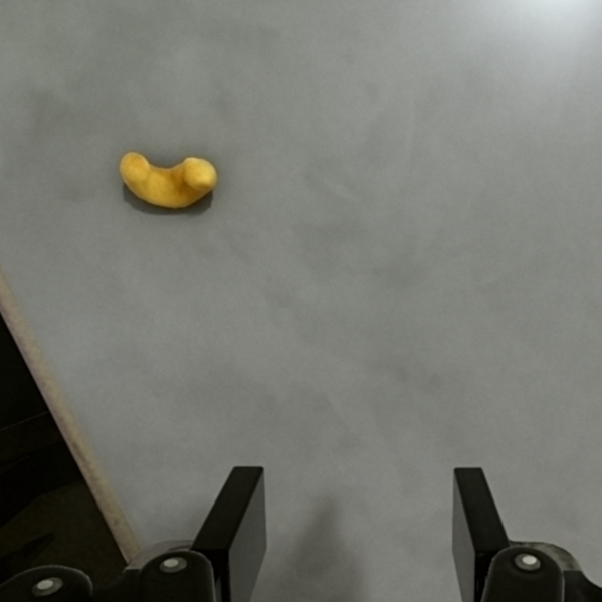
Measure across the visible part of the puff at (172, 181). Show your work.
True span ≈ 3.6 cm
Edges: (122, 177), (214, 185)
Span in pixels = √((214 − 122)² + (185 − 177)²) = 92 px
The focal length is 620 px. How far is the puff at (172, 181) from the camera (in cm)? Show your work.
Distance from the camera = focal length × true span / span in pixels = 620 × 3.6 / 92 = 24.3 cm
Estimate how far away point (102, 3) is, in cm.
25.6
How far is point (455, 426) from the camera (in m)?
0.281
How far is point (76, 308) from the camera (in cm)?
27.3
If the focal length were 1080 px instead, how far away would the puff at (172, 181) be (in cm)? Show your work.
Distance from the camera = focal length × true span / span in pixels = 1080 × 3.6 / 92 = 42.3 cm
